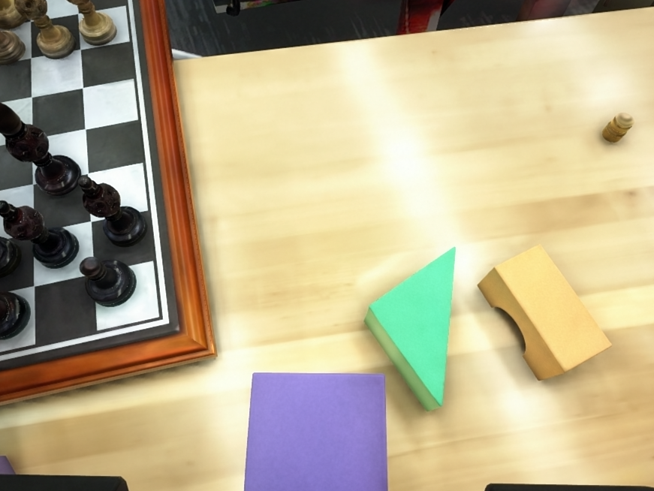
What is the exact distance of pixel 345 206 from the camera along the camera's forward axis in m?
0.377

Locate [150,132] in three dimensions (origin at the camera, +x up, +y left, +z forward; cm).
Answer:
(8.6, 13.4, 37.5)

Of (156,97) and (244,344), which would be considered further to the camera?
(156,97)

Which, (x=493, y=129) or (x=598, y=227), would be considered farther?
(x=493, y=129)

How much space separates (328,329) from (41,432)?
7.70 inches

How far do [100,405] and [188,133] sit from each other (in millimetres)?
215

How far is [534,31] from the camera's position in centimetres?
44.7

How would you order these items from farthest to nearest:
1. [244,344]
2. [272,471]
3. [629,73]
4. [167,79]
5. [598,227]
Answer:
[629,73]
[167,79]
[598,227]
[244,344]
[272,471]

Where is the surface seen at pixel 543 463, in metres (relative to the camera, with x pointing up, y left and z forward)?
(-0.138, -0.137, 0.309)

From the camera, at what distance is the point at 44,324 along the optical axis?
1.042ft

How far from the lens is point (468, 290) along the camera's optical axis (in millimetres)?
352

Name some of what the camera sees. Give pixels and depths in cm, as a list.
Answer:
- green triangle block (413, 332): 30.3 cm
- arch block (510, 284): 31.5 cm
- black bishop (62, 181): 34.7 cm

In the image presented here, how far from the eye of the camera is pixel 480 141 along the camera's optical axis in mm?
401

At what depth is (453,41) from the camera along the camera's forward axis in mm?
441

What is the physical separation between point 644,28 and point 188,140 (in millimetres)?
417

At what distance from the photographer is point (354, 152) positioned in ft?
1.297

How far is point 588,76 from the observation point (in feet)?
1.405

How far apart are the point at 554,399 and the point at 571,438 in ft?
0.081
